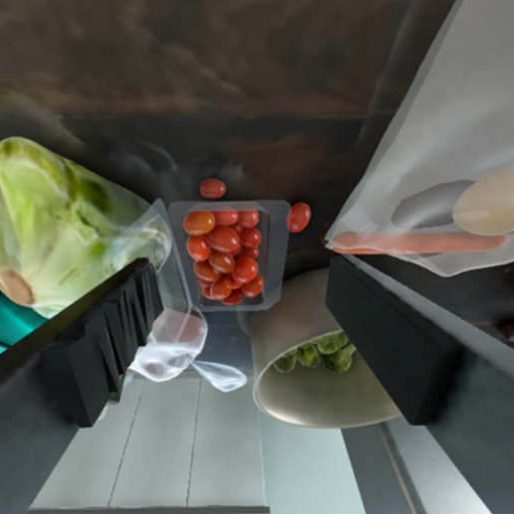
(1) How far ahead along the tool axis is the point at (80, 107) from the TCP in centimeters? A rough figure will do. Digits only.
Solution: 15
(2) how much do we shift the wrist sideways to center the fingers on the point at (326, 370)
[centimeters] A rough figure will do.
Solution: 16 to the right
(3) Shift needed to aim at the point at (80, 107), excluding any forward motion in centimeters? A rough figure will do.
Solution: 13 to the left, 9 up
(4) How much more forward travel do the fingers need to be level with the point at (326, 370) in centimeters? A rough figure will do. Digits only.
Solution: 24
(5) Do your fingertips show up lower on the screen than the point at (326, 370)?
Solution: no
